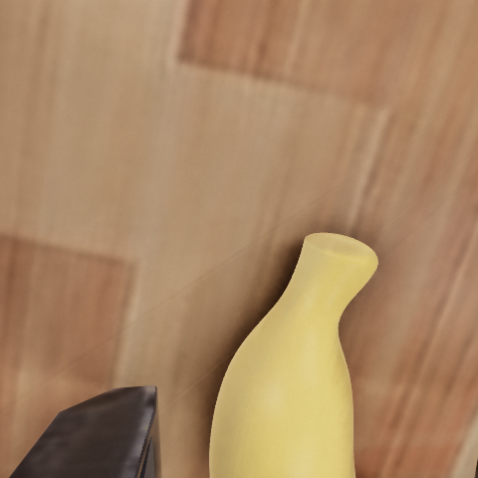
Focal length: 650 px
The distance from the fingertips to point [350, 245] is 2.8 cm.
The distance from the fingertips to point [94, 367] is 4.0 cm.
